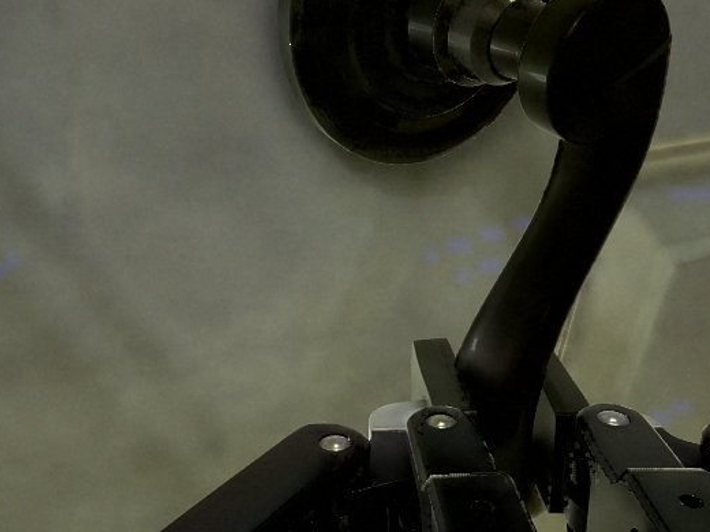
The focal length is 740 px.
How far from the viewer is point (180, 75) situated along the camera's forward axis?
0.14 meters

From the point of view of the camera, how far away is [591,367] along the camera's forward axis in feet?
0.89

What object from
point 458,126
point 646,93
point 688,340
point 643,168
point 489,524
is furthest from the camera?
point 688,340

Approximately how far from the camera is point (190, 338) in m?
0.17

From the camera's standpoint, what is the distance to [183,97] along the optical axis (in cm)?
13.9

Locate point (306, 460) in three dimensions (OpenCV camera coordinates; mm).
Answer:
(-7, 30, 113)

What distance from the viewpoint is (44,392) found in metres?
0.15

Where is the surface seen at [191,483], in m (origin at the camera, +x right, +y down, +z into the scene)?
(-0.041, 0.055, 0.186)

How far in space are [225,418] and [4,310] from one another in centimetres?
6.2

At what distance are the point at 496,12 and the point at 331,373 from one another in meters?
0.10

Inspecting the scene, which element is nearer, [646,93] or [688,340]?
[646,93]

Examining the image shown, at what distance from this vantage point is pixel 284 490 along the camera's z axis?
4.16 inches

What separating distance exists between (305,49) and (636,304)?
171 millimetres

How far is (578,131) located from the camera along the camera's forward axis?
0.12 metres

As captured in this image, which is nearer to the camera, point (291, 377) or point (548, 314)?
point (548, 314)

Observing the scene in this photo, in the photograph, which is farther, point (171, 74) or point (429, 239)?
point (429, 239)

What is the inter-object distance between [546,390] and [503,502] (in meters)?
0.05

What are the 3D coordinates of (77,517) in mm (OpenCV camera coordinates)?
(-65, 59, 172)

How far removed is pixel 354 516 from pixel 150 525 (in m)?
0.09

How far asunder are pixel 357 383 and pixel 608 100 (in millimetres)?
108

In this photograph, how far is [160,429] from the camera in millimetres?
173

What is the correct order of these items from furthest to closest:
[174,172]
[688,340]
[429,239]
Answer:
[688,340], [429,239], [174,172]

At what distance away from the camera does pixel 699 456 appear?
124mm
